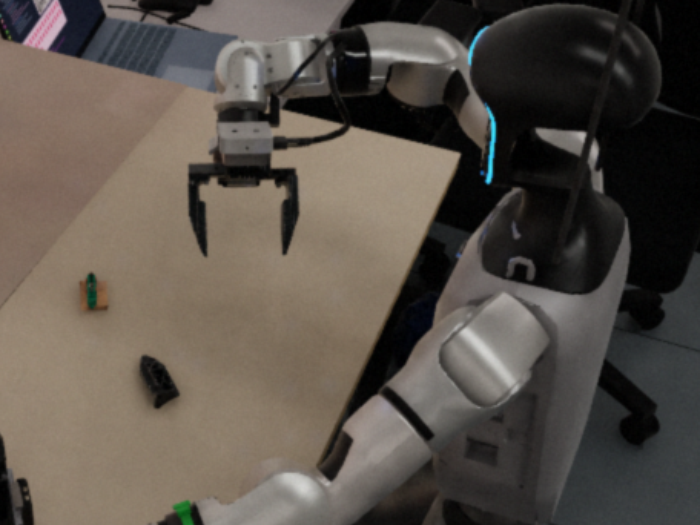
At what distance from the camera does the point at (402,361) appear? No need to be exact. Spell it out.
two hundred seventeen centimetres

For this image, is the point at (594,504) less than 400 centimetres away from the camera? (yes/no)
yes

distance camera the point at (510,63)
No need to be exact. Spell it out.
ninety-two centimetres

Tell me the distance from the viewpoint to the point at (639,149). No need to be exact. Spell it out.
two hundred twenty-nine centimetres

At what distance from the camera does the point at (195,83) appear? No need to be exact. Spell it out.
two hundred three centimetres

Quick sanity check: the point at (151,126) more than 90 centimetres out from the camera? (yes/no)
yes

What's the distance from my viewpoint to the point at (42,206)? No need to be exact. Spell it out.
one hundred fifty-one centimetres

